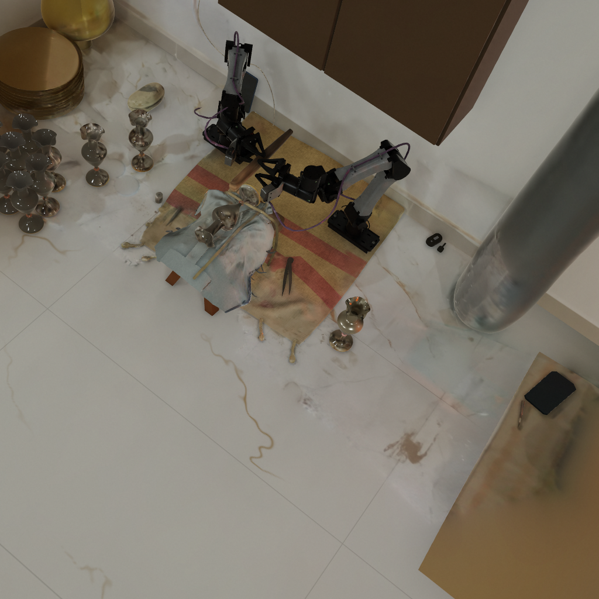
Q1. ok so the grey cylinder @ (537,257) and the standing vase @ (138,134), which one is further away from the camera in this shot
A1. the standing vase

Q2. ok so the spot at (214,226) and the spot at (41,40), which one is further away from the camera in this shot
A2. the spot at (41,40)

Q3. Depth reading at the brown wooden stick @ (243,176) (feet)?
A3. 7.3 feet

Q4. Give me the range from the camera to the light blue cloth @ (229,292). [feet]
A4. 7.5 feet

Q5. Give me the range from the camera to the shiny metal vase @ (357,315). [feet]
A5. 7.6 feet

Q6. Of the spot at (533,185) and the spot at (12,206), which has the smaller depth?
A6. the spot at (533,185)

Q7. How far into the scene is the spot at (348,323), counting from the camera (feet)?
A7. 7.6 feet

